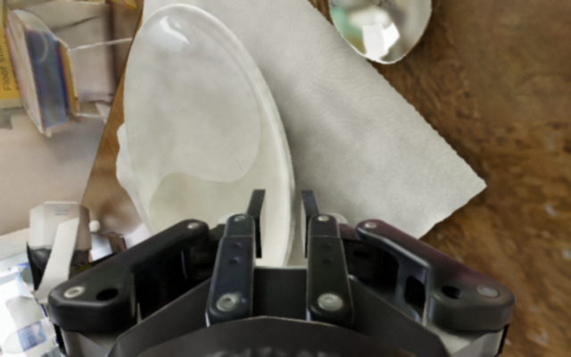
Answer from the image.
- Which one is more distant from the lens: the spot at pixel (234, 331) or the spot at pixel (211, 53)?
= spot at pixel (211, 53)
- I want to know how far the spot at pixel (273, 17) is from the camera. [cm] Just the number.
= 19.3
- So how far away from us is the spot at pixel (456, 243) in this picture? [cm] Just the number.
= 15.6
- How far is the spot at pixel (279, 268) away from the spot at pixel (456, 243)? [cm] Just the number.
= 9.1
